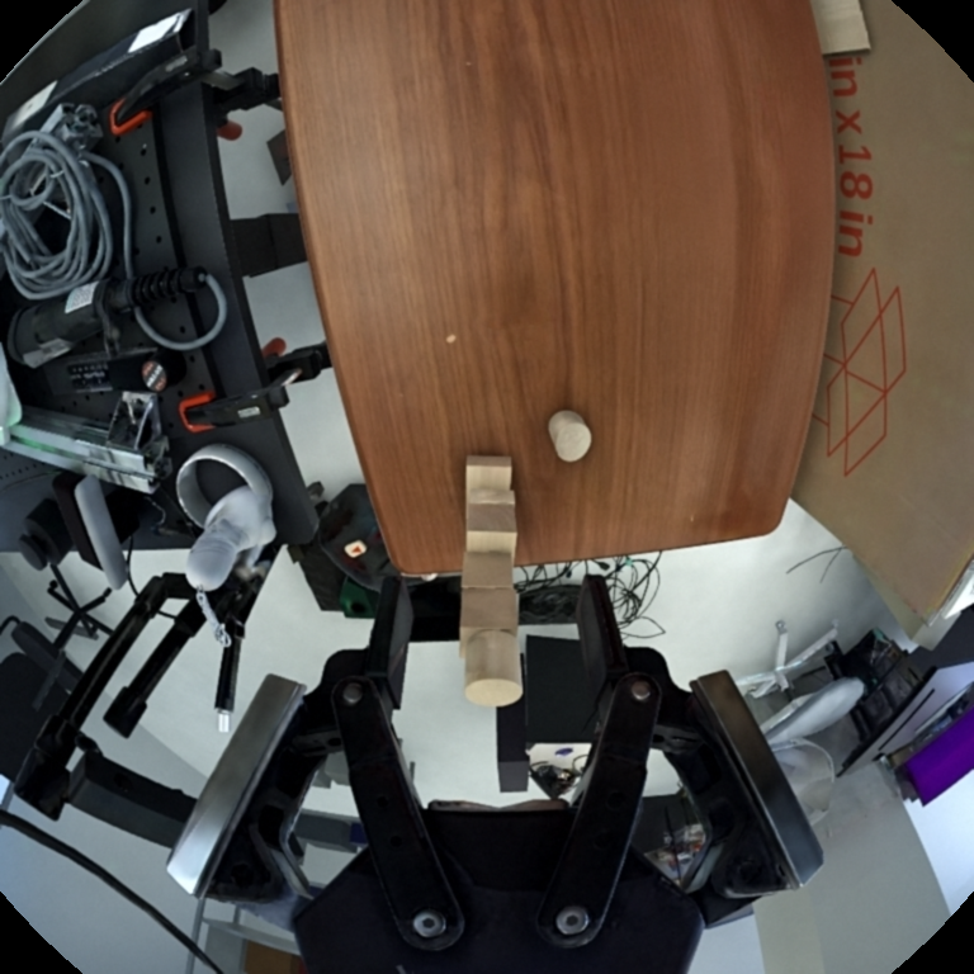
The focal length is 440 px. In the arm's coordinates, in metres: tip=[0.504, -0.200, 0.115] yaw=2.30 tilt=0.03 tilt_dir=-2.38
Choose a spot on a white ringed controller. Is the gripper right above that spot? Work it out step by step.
White ringed controller: pixel (204, 566)
Spot straight below the gripper: (491, 400)
Gap right in the picture ≈ -0.214 m
Gap up in the picture ≈ -0.095 m
Picture right, in the arm's axes = (cos(yaw), sin(yaw)) = (cos(2.30), sin(2.30)) = (-0.666, 0.746)
Picture up, in the arm's axes = (-sin(yaw), cos(yaw)) = (-0.746, -0.666)
Move = gap right × picture right + gap up × picture up = -0.214 × (-0.666, 0.746) + (-0.095) × (-0.746, -0.666) = (0.213, -0.096) m
Target = tip + move = (0.504, -0.200) + (0.213, -0.096) = (0.717, -0.296) m
Distance to move = √(0.213² + (-0.096)²) = 0.234 m
Lined up (within 0.02 m)? 0.234 ≥ 0.02, so no
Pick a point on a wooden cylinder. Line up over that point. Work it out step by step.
Wooden cylinder: pixel (495, 649)
Spot straight below the gripper: (491, 400)
Gap right in the picture ≈ 0.001 m
Gap up in the picture ≈ -0.075 m
Picture right, in the arm's axes = (cos(yaw), sin(yaw)) = (cos(2.30), sin(2.30)) = (-0.666, 0.746)
Picture up, in the arm's axes = (-sin(yaw), cos(yaw)) = (-0.746, -0.666)
Move = gap right × picture right + gap up × picture up = 0.001 × (-0.666, 0.746) + (-0.075) × (-0.746, -0.666) = (0.055, 0.051) m
Target = tip + move = (0.504, -0.200) + (0.055, 0.051) = (0.559, -0.149) m
Distance to move = √(0.055² + 0.051²) = 0.075 m
Lined up already (within 0.02 m)? 0.075 ≥ 0.02, so no
